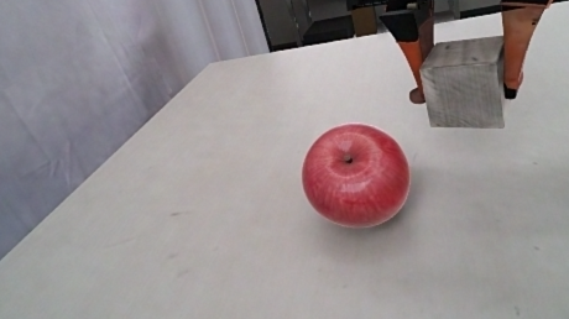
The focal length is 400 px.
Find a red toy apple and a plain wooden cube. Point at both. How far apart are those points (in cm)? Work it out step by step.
Red toy apple: at (356, 165), depth: about 27.9 cm
Plain wooden cube: at (464, 89), depth: about 26.8 cm
Difference across the image: about 8.8 cm
Depth difference = 27.9 - 26.8 = 1.1 cm
Straight-line distance = sqrt(difference across the image^2 + depth difference^2) = sqrt(8.8^2 + 1.1^2) = 8.9 cm
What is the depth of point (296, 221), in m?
0.338
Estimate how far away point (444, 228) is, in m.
0.289
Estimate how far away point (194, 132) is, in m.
0.556
